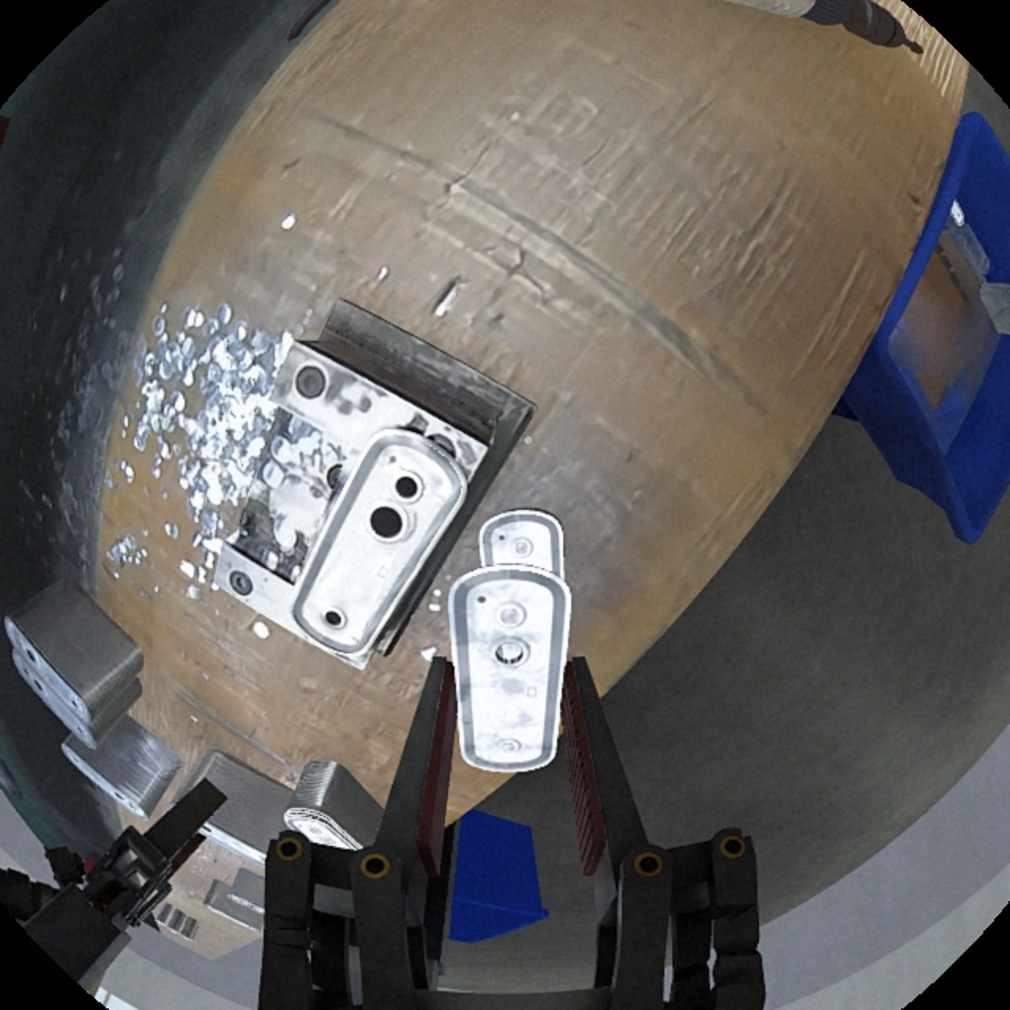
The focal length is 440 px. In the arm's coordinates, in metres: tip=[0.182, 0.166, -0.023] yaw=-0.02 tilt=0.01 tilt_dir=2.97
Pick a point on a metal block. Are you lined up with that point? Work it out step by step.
Metal block: pixel (351, 508)
Going straight down, the gripper lands at: (509, 592)
Error right in the image ≈ -0.056 m
Error up in the image ≈ 0.056 m
Image right, in the arm's axes = (cos(yaw), sin(yaw)) = (cos(-0.02), sin(-0.02)) = (1.000, -0.020)
Image up, in the arm's axes = (-sin(yaw), cos(yaw)) = (0.020, 1.000)
Move = error right × image right + error up × image up = -0.056 × (1.000, -0.020) + 0.056 × (0.020, 1.000) = (-0.055, 0.057) m
New position = tip + move = (0.182, 0.166) + (-0.055, 0.057) = (0.127, 0.223) m
Length of the move = √((-0.055)² + 0.057²) = 0.079 m
Lined up (within 0.02 m)? 0.079 ≥ 0.02, so no
